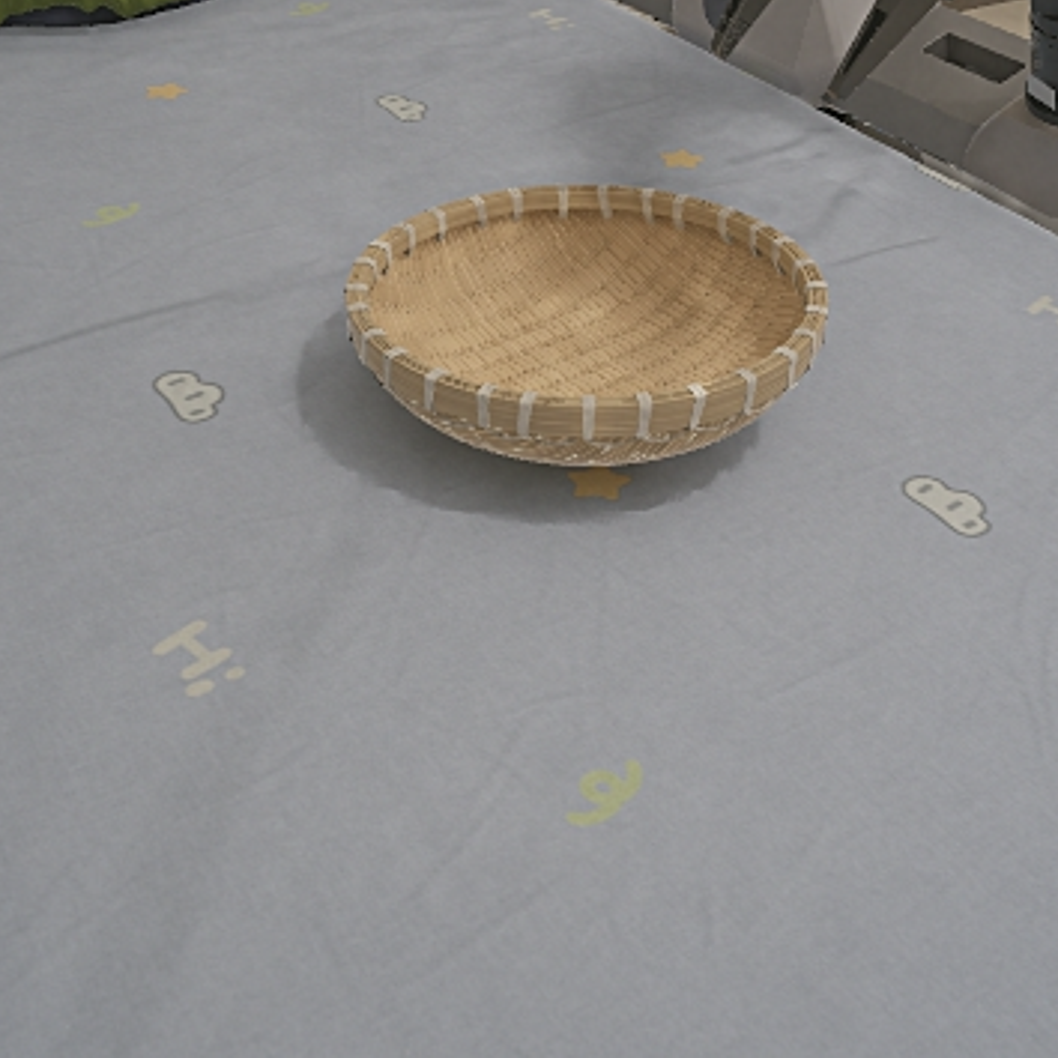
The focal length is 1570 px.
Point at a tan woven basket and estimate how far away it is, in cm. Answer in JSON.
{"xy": [470, 336], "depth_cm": 99.5}
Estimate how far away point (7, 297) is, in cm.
101.7
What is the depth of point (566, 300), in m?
1.030
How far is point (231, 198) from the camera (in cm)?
115.2
